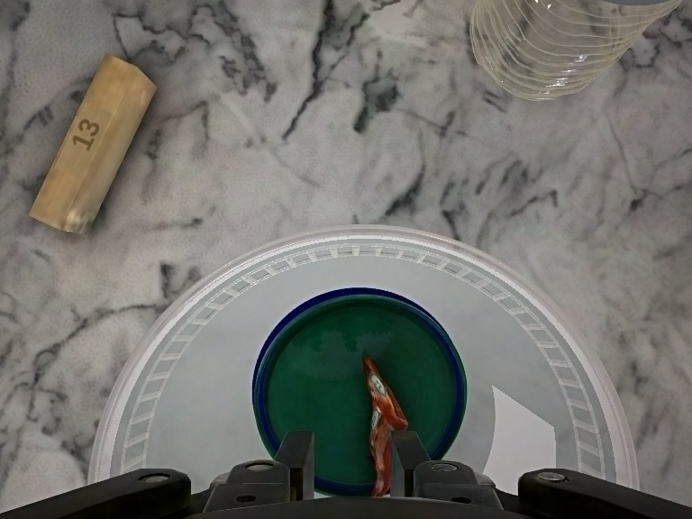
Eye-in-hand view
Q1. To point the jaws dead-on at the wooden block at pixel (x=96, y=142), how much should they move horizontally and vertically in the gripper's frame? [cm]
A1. left by 10.4cm, up by 10.9cm

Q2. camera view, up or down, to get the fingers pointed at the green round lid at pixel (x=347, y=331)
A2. up

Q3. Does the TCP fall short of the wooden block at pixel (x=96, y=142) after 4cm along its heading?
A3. yes

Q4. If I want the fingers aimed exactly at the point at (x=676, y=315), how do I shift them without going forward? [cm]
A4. right by 14.5cm, up by 3.7cm

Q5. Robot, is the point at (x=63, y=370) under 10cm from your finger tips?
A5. no

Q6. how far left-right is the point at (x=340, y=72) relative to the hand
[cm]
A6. left by 0.4cm

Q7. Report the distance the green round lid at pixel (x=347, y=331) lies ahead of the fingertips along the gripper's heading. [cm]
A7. 7.9cm

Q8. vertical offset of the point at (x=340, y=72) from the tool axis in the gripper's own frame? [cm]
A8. up by 14.7cm

